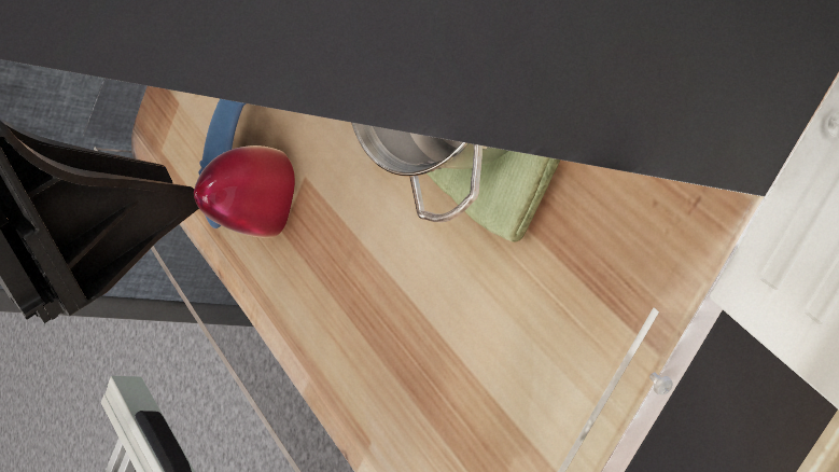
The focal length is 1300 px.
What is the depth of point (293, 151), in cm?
62.1
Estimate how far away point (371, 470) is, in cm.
54.9
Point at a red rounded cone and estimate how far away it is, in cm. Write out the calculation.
Position in the image: (261, 183)
Edge pixels: (199, 176), (291, 199)
Span in the image = √((291 - 199)² + (199 - 176)²) = 95 px
Physical span ≈ 4.5 cm
Depth = focal length · physical span / span in the image = 1300 · 4.5 / 95 = 61.6 cm
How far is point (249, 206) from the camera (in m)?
0.605
